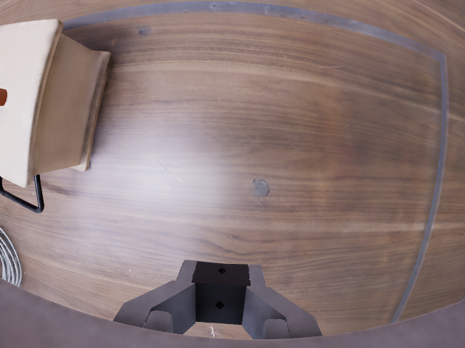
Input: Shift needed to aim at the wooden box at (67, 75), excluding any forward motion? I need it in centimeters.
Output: left 15.8 cm; up 12.1 cm
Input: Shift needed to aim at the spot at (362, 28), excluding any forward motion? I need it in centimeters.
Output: right 16.8 cm; up 20.1 cm
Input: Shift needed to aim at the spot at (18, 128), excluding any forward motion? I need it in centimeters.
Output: left 18.1 cm; up 7.0 cm
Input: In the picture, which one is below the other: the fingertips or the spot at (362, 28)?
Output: the fingertips
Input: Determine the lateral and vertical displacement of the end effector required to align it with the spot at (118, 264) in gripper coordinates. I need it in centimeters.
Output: left 15.2 cm; down 11.0 cm
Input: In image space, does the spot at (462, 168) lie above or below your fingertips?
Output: above
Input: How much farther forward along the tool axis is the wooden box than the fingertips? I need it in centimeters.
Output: 11.2 cm
